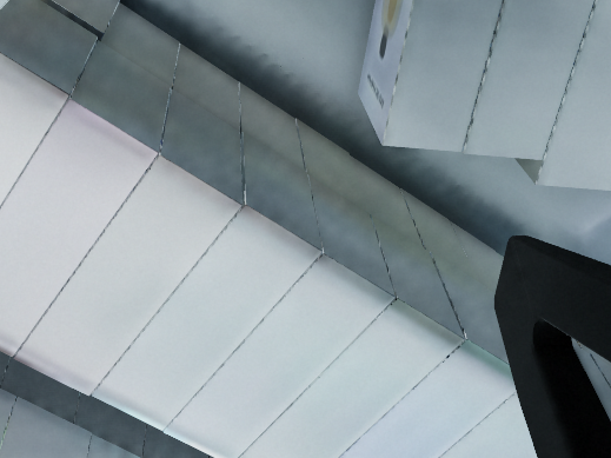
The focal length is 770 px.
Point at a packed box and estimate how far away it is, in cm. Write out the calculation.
Location: (550, 2)
Edges: (492, 39), (574, 62)
Span in the image = √((574 − 492)² + (62 − 39)²) = 85 px
Actual span ≈ 2.9 cm
Distance = focal length × actual span / span in the image = 770 × 2.9 / 85 = 26.3 cm
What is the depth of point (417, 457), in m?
0.269
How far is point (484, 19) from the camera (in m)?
0.246
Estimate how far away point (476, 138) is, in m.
0.266
